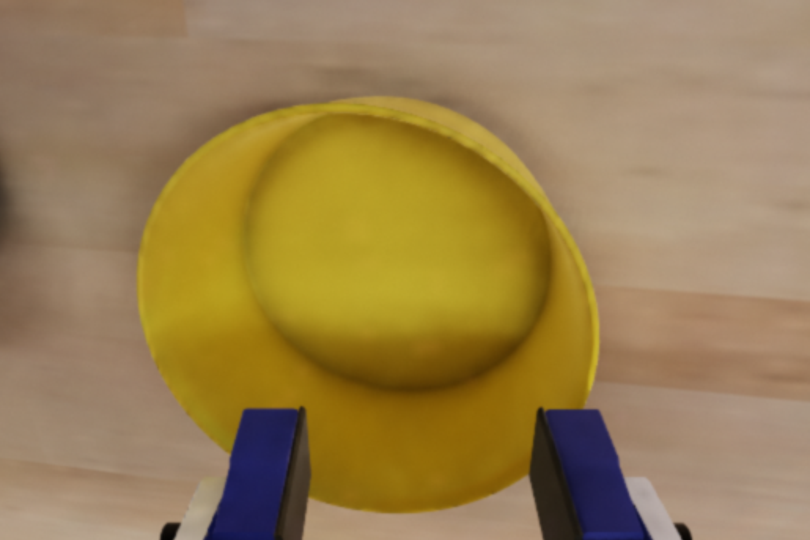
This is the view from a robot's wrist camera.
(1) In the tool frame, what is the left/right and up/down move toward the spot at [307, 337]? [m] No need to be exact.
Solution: Move the gripper 0.03 m left and 0.03 m down.
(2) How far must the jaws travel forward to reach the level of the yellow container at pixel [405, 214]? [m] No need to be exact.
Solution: 0.09 m more.
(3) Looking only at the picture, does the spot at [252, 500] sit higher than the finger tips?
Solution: No.
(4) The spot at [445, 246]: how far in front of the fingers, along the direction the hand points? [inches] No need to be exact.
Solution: 3 in or so.
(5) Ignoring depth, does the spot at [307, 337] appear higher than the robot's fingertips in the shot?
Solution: Yes.
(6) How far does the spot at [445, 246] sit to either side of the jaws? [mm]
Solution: My estimate is 10 mm right.
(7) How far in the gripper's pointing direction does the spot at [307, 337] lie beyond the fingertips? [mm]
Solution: Looks like 94 mm.
